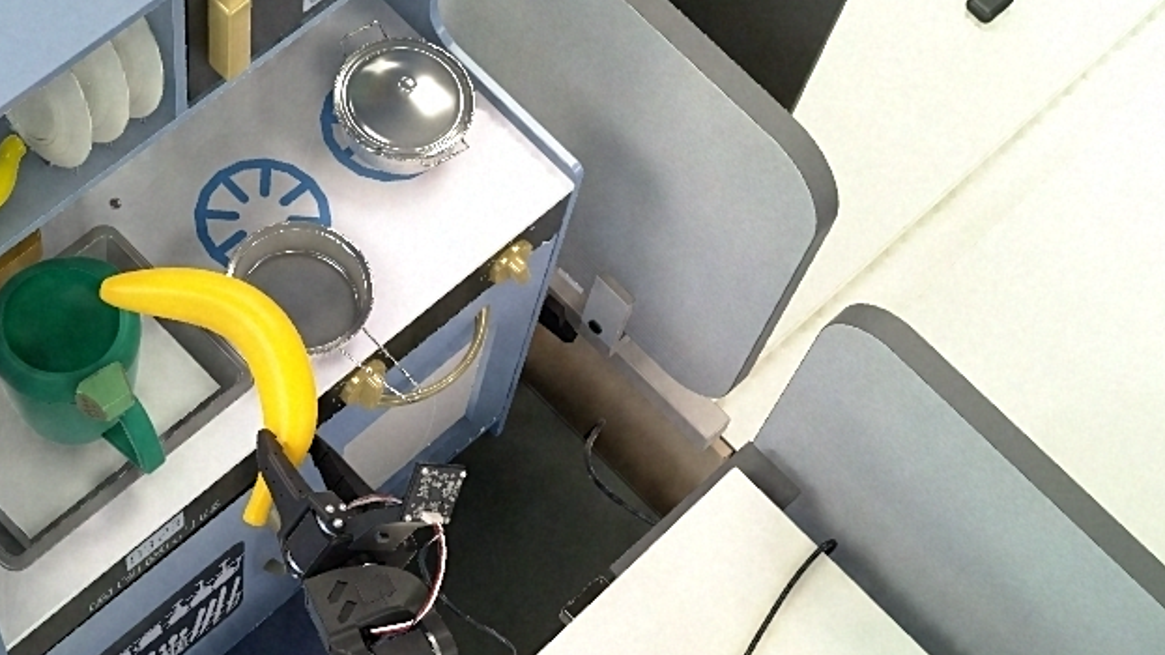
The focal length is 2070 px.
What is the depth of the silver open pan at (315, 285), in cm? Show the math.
Actual span ~ 16.0 cm
Edges: (260, 229), (420, 390)
Span in pixels = sqrt((420 - 260)**2 + (390 - 229)**2) = 227 px
Depth = focal length * actual span / span in pixels = 2070 * 16.0 / 227 = 145.9 cm
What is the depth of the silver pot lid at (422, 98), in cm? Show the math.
Actual span ~ 9.2 cm
Edges: (338, 98), (469, 98)
Span in pixels = 469 - 338 = 131 px
Depth = focal length * actual span / span in pixels = 2070 * 9.2 / 131 = 145.4 cm
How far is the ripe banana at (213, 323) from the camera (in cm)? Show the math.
Actual span ~ 12.7 cm
Edges: (152, 269), (317, 414)
Span in pixels = sqrt((317 - 152)**2 + (414 - 269)**2) = 220 px
Depth = focal length * actual span / span in pixels = 2070 * 12.7 / 220 = 119.5 cm
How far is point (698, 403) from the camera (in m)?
1.852
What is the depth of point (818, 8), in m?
1.662
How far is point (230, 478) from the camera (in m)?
1.397
